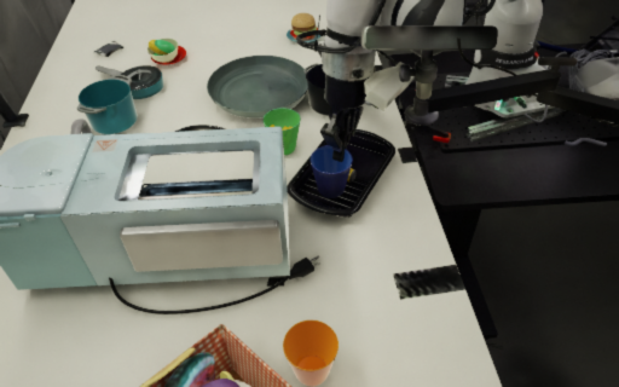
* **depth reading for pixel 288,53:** 1.410 meters
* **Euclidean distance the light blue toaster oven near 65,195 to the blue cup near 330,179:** 0.438 meters
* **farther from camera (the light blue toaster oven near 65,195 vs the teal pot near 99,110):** the teal pot
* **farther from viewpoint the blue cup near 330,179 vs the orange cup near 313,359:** the blue cup
